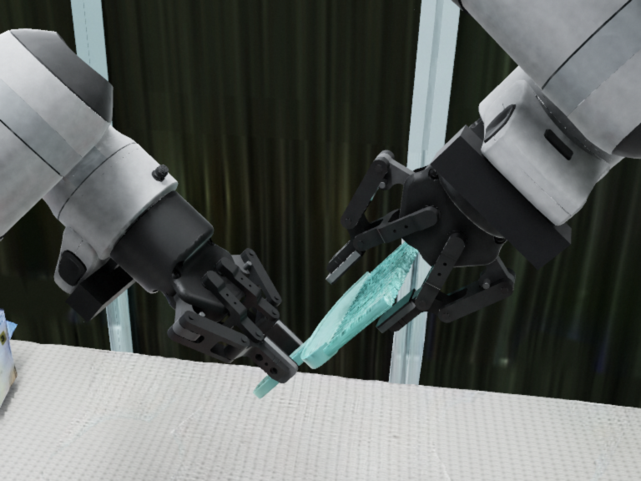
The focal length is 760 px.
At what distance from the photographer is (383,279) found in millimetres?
566

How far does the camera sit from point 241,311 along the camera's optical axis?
60.4cm

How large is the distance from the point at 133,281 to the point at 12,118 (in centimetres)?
21.9

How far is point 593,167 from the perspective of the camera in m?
0.449

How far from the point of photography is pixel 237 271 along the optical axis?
0.632 m

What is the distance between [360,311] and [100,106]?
228 mm

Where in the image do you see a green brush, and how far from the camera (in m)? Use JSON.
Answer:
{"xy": [396, 267], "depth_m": 0.558}

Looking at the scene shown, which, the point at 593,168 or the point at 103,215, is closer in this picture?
the point at 593,168

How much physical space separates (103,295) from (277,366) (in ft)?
0.501

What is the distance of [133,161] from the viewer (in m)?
0.591

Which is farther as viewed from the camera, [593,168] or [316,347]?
[316,347]

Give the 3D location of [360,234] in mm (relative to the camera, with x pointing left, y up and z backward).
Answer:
(-29, 5, -553)

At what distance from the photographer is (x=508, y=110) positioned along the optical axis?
447 millimetres

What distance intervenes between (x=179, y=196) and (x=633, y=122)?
36.9 cm

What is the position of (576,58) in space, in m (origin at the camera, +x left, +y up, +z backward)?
(-0.119, 0.084, -0.355)

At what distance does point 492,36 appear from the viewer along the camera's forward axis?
1.293 feet

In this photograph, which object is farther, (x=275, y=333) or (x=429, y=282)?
(x=275, y=333)

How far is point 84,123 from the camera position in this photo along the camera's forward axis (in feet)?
1.669
